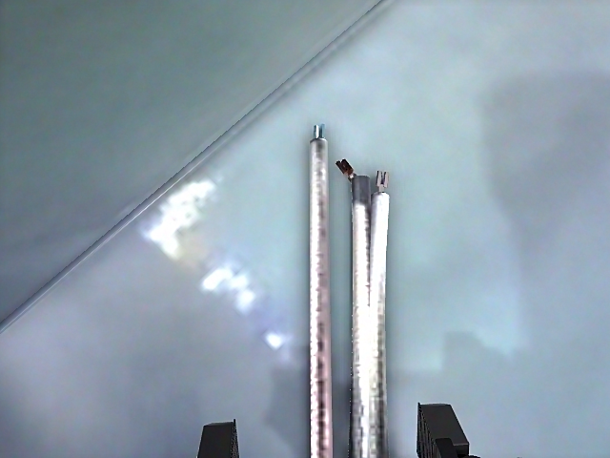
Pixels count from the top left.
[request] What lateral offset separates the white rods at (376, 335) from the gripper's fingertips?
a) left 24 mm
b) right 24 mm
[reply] b) right 24 mm
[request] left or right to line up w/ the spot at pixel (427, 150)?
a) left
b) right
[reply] b) right
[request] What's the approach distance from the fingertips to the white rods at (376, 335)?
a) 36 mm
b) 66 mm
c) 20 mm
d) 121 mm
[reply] b) 66 mm
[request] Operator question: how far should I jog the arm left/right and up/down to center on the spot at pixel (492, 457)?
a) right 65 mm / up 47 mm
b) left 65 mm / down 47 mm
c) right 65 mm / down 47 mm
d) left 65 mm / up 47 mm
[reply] c) right 65 mm / down 47 mm
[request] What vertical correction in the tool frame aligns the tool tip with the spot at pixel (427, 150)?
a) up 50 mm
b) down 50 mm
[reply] a) up 50 mm
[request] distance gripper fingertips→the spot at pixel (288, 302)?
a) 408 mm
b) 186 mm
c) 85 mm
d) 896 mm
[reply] c) 85 mm
